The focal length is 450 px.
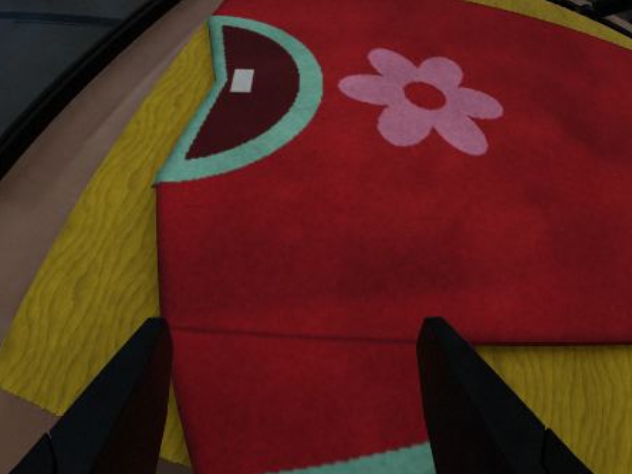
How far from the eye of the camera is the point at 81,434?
2.16 inches

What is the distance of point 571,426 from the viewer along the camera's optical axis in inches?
6.38

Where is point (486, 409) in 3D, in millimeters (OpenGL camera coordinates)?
(28, -27, -64)

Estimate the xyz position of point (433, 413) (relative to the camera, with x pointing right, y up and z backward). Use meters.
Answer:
(0.023, -0.034, -0.081)

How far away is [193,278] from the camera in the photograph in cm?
18.0

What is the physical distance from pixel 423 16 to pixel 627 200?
0.203m

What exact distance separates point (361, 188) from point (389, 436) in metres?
0.115

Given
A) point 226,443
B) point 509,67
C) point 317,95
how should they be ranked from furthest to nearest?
point 509,67
point 317,95
point 226,443

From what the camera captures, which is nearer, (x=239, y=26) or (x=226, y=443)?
(x=226, y=443)

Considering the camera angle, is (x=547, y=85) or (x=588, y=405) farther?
(x=547, y=85)

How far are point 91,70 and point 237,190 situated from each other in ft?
0.945

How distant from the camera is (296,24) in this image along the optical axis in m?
0.294

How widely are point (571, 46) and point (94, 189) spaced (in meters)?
0.394

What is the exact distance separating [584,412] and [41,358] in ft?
0.781

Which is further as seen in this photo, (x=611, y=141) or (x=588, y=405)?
(x=611, y=141)

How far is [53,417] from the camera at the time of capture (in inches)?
8.50

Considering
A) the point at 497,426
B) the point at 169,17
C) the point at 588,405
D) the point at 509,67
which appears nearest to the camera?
the point at 497,426

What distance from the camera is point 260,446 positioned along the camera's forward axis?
0.146m

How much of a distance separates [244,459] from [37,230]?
24.4 cm

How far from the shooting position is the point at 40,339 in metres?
0.162

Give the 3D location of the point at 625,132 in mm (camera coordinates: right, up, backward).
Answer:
(231, 81, -274)

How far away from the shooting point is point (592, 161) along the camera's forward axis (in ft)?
0.818

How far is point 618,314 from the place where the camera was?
0.190 meters
